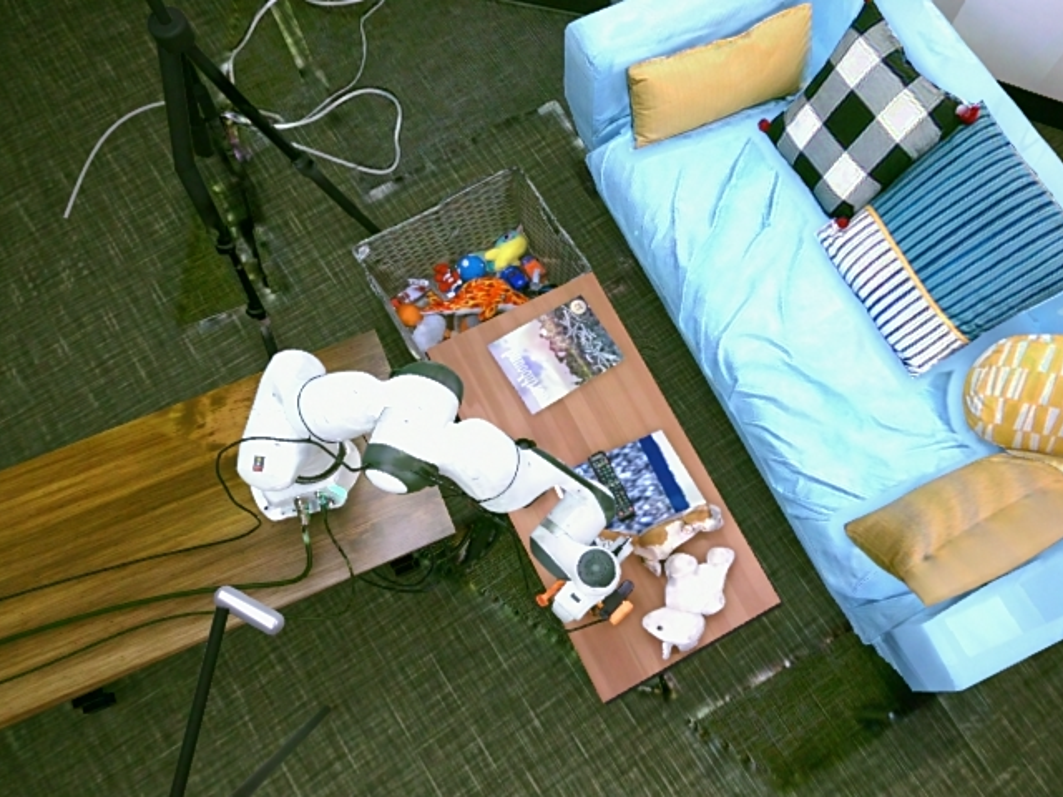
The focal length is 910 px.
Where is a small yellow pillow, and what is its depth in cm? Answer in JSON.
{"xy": [761, 83], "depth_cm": 233.1}
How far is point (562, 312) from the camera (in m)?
2.184
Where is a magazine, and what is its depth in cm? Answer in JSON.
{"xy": [533, 349], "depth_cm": 215.2}
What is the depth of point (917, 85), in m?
2.181
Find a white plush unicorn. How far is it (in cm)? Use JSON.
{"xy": [686, 601], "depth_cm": 193.4}
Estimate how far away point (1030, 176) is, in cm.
206.6
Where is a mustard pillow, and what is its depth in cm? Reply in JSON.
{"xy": [1000, 520], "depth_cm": 188.1}
